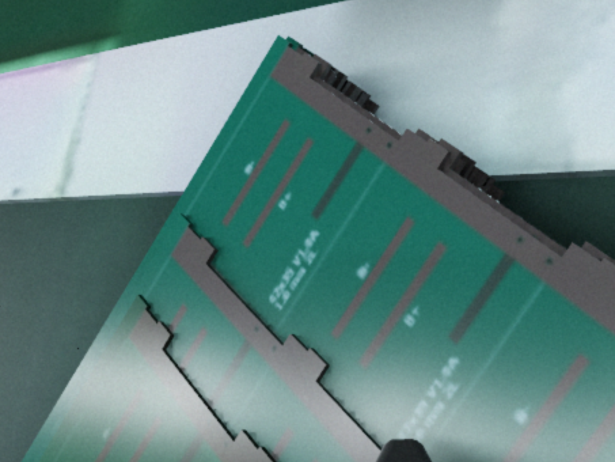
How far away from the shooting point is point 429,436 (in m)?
0.115

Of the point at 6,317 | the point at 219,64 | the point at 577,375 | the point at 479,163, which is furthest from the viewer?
the point at 6,317

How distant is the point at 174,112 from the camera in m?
0.208

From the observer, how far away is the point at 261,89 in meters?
0.156

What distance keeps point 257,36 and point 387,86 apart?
4.5 cm

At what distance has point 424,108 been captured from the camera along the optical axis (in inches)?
6.14

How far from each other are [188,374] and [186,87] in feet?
0.281

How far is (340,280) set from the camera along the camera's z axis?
132 millimetres

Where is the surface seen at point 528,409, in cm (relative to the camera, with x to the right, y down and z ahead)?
(2.9, 2.4, 10.6)

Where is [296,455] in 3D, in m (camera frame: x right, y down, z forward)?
(-0.002, 0.035, 0.128)

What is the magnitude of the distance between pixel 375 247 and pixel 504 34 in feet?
0.166

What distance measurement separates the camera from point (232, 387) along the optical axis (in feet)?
0.460

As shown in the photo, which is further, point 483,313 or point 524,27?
point 524,27

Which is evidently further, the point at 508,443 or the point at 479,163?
the point at 479,163

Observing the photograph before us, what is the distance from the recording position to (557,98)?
5.41 inches

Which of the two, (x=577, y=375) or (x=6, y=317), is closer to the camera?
(x=577, y=375)

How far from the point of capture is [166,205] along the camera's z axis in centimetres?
20.5

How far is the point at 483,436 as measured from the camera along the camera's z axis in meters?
0.109

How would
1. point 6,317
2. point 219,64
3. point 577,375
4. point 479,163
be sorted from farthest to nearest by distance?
point 6,317
point 219,64
point 479,163
point 577,375

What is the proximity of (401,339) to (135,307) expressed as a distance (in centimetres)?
6.1

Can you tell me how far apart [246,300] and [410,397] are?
0.129 ft

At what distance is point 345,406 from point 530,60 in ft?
0.227

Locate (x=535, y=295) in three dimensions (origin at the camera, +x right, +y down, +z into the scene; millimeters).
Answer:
(31, 9, 109)
